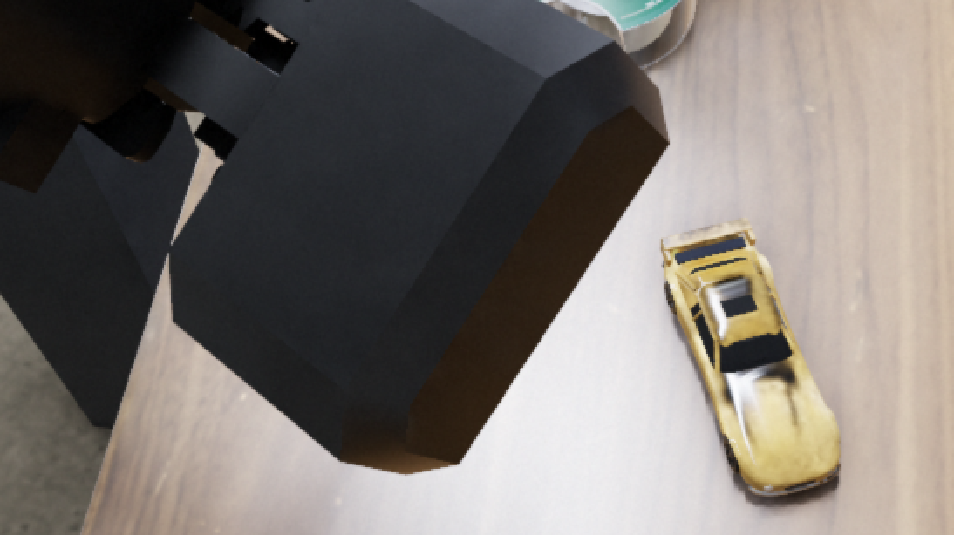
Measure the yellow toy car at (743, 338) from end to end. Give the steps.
Real span ≈ 7.8 cm
Edge pixels: (701, 228), (800, 489)
Apparent span = √((800 − 701)² + (489 − 228)²) = 279 px
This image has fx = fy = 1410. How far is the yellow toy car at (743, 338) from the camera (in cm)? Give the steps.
Distance from the camera = focal length × real span / apparent span = 1410 × 7.8 / 279 = 39.4 cm
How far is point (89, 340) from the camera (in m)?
1.196
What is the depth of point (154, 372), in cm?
41.0
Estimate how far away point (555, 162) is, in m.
0.165
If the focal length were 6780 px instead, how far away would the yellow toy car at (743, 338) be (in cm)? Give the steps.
Distance from the camera = focal length × real span / apparent span = 6780 × 7.8 / 279 = 189.5 cm
